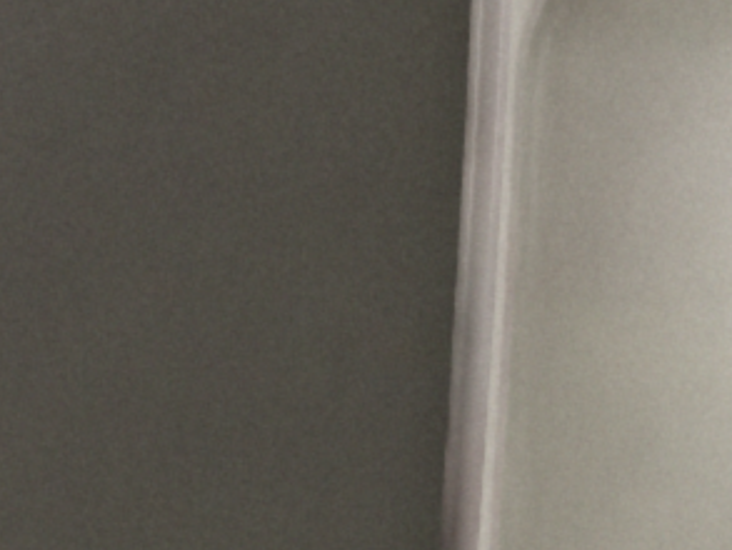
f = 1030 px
Estimate how far the spot at pixel 183,66 lies from the spot at pixel 303,378 in the physical scene. Give it in m. Round it.
Answer: That's roughly 0.06 m.
How far from the camera would you say the spot at pixel 33,78 is? Give it in m. Round it.
Answer: About 0.18 m from the camera.
I need to know: is the spot at pixel 303,378 over 0.3 m from the camera? (Y/N)
Answer: N
In this picture, how far from the camera is the spot at pixel 196,481? Give it in m. Round it.
Answer: 0.18 m or so.
How far does the camera sit from the spot at pixel 678,278? Give it in m. Round it.
Answer: I'd estimate 0.17 m.
Range to the spot at pixel 348,451? Give it in m. Round it.
Answer: It's 0.18 m away.
In three-dimensional space, how far apart are the spot at pixel 108,216 and the spot at pixel 678,278? Give it in m. Round it.
Answer: ~0.10 m
